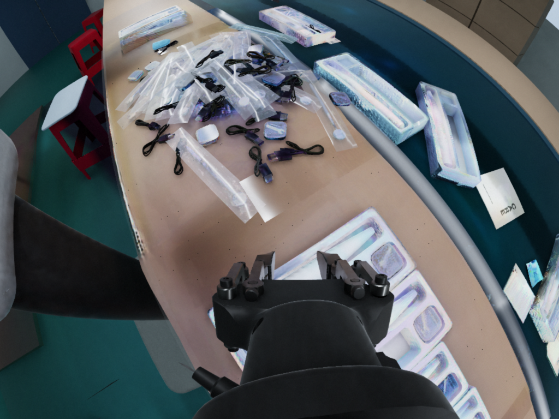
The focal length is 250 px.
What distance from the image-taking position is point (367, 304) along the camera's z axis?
10.4 cm

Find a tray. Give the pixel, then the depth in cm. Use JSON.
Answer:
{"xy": [447, 159], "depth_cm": 37.3}

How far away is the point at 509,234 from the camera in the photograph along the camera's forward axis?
0.34 metres

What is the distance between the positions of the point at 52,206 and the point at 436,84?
2.25 meters

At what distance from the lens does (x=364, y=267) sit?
136mm

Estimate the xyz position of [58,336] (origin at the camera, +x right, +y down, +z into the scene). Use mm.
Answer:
(-1341, 771, 911)

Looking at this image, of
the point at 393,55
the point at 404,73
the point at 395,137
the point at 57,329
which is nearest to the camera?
the point at 395,137

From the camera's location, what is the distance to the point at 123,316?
337 mm

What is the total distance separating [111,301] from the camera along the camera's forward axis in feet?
0.94

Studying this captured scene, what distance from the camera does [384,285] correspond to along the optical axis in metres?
0.11

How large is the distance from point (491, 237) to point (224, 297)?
49.0 centimetres

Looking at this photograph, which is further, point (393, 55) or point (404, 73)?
point (393, 55)

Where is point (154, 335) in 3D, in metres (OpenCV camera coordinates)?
(-0.465, 0.469, 0.744)

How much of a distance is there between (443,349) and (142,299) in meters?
0.48

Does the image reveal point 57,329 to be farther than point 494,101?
Yes

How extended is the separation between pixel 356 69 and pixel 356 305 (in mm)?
550

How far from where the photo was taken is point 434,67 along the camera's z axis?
1.788 ft

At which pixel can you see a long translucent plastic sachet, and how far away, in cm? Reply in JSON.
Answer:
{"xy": [232, 193], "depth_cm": 36.2}

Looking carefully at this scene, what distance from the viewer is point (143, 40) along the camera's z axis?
59.7 cm
